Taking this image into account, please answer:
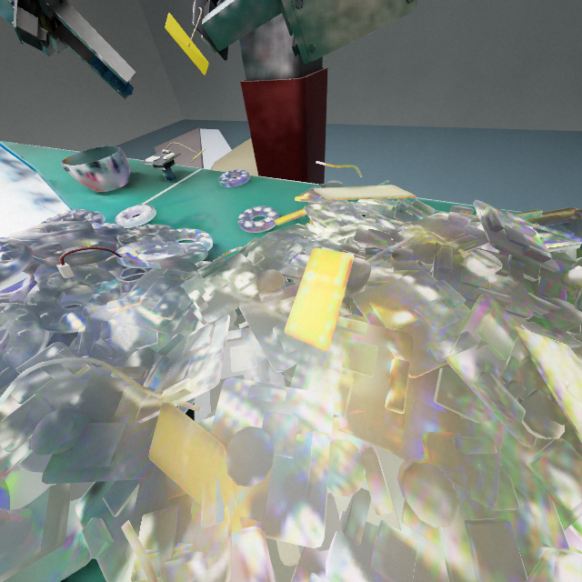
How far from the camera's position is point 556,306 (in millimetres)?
93

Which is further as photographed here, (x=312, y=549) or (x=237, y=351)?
(x=237, y=351)

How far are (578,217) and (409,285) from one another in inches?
4.67

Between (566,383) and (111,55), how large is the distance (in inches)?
21.14

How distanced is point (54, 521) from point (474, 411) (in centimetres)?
15.2

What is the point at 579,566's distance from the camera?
2.04 inches

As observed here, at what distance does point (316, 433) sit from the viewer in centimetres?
6.4

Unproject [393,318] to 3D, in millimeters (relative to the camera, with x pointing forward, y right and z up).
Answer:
(82, 39, -11)

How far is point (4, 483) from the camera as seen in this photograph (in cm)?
8.1

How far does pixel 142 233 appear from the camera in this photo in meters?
0.18

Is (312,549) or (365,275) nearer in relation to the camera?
(312,549)

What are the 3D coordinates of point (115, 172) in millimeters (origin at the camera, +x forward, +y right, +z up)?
(279, -229, 155)

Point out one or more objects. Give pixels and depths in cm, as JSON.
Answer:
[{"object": "translucent housing", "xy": [100, 171], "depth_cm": 26.8}]

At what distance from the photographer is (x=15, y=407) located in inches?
3.21

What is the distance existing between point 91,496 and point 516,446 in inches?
5.95

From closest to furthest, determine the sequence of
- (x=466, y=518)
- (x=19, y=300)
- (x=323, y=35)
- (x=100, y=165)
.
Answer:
(x=466, y=518), (x=19, y=300), (x=323, y=35), (x=100, y=165)

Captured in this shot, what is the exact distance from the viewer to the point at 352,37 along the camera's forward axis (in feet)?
0.53

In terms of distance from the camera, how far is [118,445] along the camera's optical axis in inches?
3.05
